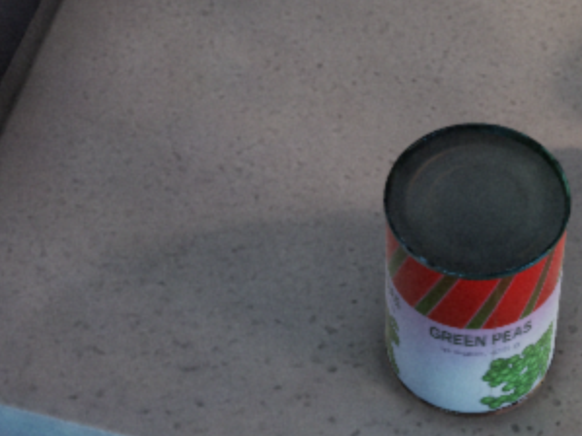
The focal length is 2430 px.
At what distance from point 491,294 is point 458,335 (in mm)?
34

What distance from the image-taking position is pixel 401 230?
3.174 ft

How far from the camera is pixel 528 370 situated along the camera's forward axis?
102.7cm

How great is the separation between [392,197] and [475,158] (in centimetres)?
3.9

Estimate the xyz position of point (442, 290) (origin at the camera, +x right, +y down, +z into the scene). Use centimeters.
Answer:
(6.0, 2.9, 96.5)

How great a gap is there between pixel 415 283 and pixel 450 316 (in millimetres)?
20

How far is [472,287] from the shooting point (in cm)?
95.7

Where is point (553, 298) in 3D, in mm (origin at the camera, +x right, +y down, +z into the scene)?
(109, 33, 1000)

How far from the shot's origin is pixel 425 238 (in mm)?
965

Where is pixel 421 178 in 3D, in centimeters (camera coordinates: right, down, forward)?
(5.3, -1.6, 98.2)

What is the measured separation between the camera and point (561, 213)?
97.0 centimetres

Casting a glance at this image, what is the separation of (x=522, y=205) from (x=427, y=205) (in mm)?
38

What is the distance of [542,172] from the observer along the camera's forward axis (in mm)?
981

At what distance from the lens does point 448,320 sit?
3.220 feet

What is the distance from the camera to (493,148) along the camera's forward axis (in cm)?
98.8

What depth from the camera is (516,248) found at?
961mm
